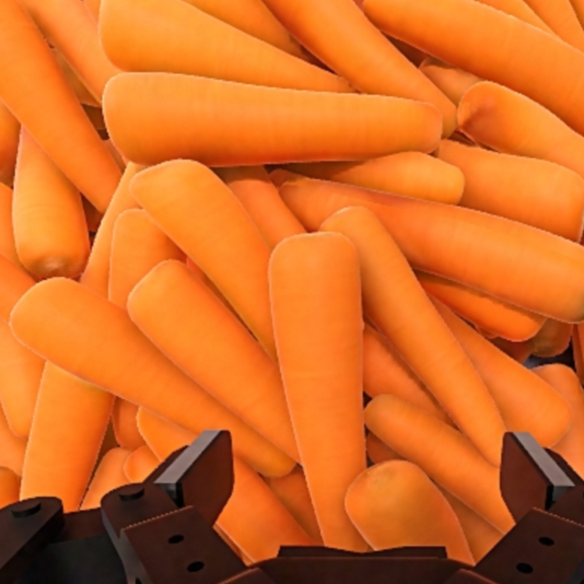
Range to pixel [261, 321]? 268 mm
Compare pixel [137, 491] with pixel [495, 160]: which one is closer to the camera? pixel [137, 491]
Give me the depth of pixel [121, 331]. 266 mm
